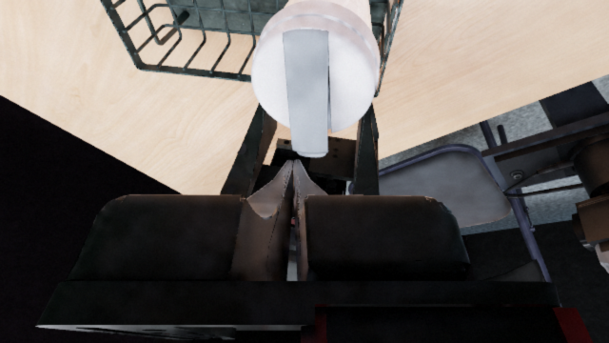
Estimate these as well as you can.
Query: How far does the camera sit from the spot at pixel column 170, row 181 (millimeters)?
Result: 650 mm
Query: How far does the camera sit from the spot at pixel column 424, row 105 (millimeters)?
Result: 358 mm
Query: How far does the camera sit from the dark green wire basket at column 189, row 11 (millimeters)?
Result: 295 mm
Query: How far does the camera sit from the spot at pixel column 585, row 298 (millimeters)?
Result: 1027 mm
